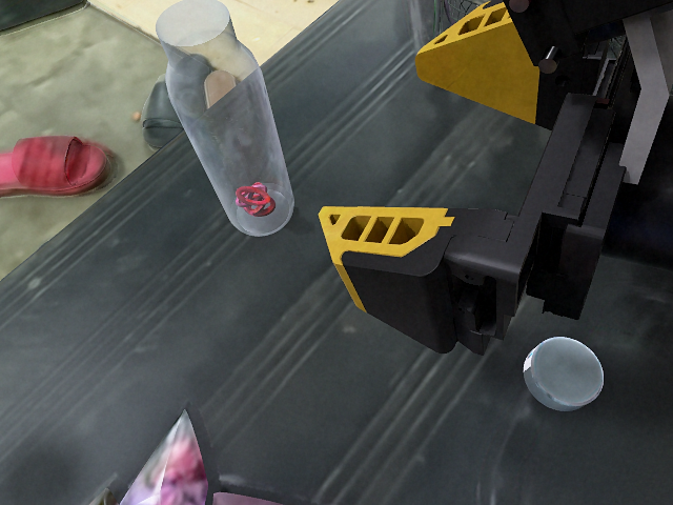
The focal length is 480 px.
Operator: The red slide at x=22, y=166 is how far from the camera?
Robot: Approximately 33 inches
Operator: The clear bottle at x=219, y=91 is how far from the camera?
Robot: Approximately 8 inches
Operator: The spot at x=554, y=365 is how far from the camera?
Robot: Approximately 10 inches
